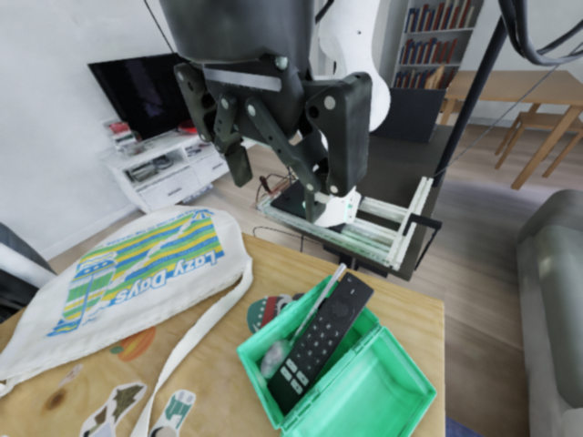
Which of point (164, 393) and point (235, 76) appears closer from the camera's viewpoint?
point (235, 76)

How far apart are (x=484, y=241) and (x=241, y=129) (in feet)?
6.564

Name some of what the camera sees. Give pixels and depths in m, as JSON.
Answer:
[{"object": "tote bag", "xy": [154, 287], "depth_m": 0.341}, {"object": "black remote", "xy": [341, 312], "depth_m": 0.231}, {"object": "teaspoon", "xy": [276, 360], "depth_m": 0.253}]

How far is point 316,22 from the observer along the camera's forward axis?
0.574 feet

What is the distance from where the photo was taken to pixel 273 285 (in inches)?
13.17

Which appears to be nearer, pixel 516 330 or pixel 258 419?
pixel 258 419

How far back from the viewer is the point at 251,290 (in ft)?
1.085

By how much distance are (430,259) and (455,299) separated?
0.284m

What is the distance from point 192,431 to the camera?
0.217m

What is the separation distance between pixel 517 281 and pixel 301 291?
1.695 m

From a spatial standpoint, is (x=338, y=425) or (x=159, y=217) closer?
(x=338, y=425)

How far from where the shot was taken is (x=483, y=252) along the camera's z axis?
1448 mm

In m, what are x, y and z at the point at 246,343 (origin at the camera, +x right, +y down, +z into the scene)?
(-0.048, 0.134, 0.222)

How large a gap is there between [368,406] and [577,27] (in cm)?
35.5

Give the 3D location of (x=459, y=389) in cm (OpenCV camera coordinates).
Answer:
(75.5, 76.7, 93.3)

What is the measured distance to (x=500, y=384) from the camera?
0.933 metres

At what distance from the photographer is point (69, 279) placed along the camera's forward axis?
373 millimetres

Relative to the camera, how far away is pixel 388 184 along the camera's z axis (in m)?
0.867
